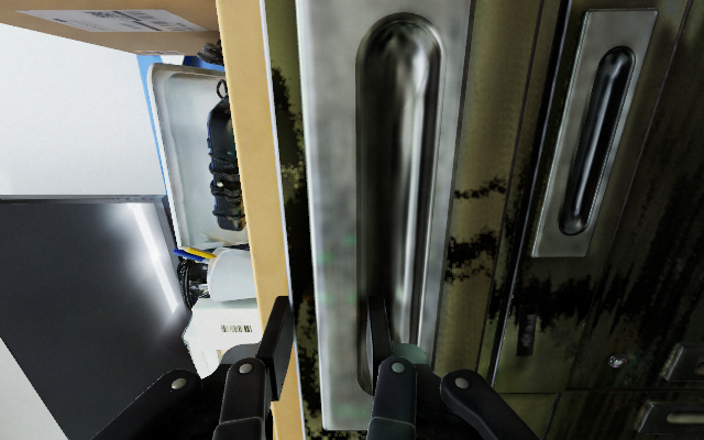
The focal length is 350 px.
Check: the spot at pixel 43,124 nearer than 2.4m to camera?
yep

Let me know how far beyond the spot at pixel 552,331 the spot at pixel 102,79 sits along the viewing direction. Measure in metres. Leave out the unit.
0.694

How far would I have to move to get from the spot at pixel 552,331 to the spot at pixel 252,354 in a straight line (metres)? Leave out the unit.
0.355

